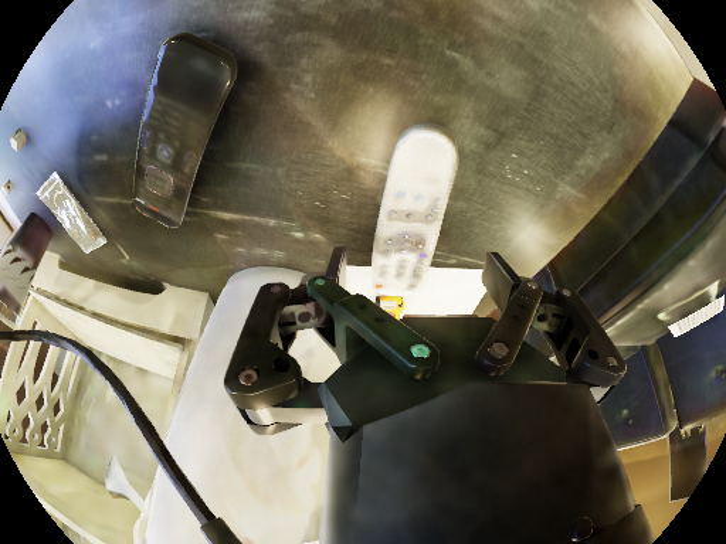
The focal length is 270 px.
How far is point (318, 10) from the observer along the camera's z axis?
91 mm

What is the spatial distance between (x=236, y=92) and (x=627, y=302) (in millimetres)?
669

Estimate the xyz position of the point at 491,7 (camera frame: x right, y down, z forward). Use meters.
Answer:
(0.065, -0.134, 0.080)

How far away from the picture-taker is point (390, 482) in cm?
3.3

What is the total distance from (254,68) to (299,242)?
0.495 ft

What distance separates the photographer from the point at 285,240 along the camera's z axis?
0.235m

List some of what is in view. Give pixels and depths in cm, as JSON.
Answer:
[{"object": "black remote", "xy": [189, 102], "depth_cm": 10.9}, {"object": "white remote", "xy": [423, 208], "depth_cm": 16.8}]

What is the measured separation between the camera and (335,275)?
126mm

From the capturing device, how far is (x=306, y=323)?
0.118 meters

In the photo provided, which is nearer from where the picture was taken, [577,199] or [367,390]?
[367,390]

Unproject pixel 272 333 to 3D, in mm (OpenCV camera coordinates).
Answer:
(-31, 21, 90)

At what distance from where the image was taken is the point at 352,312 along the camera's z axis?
9.0cm

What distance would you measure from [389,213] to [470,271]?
127 millimetres

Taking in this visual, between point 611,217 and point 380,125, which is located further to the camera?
point 611,217

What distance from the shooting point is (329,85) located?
0.127 metres

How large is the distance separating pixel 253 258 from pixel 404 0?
0.811ft

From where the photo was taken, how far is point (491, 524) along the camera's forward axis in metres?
0.021

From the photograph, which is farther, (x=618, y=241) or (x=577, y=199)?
(x=618, y=241)
